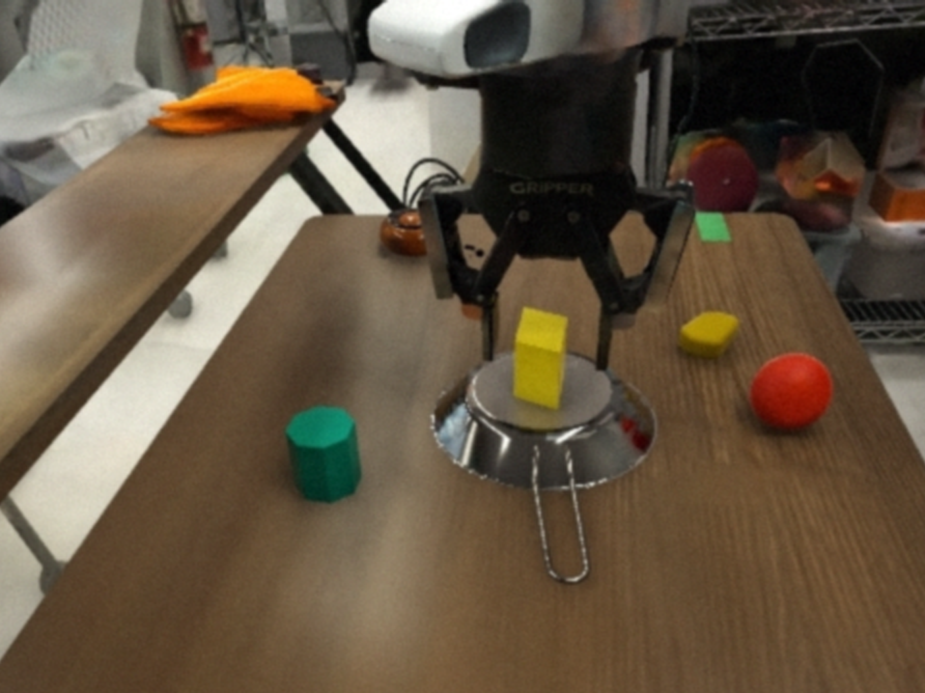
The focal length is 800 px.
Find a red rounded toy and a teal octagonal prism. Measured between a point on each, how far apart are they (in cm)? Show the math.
Red rounded toy: at (783, 400), depth ≈ 45.2 cm
Teal octagonal prism: at (317, 433), depth ≈ 44.0 cm
Difference in the image plane ≈ 26.3 cm
Depth difference = 45.2 − 44.0 = 1.2 cm
Distance = √(difference in the image plane² + depth difference²) = √(26.3² + 1.2²) = 26.3 cm
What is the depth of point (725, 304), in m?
0.595
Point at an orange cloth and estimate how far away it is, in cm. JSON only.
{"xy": [213, 114], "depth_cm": 64.9}
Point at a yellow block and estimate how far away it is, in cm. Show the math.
Position in the image: (543, 365)
Opposite edges: (537, 403), (542, 312)
Apparent span = √((542 − 537)² + (403 − 312)²) = 91 px
Physical span ≈ 5.4 cm
Distance from the camera = focal length × physical span ÷ apparent span = 800 × 5.4 ÷ 91 = 47.5 cm
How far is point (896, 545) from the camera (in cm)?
39.0
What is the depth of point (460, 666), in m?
0.356
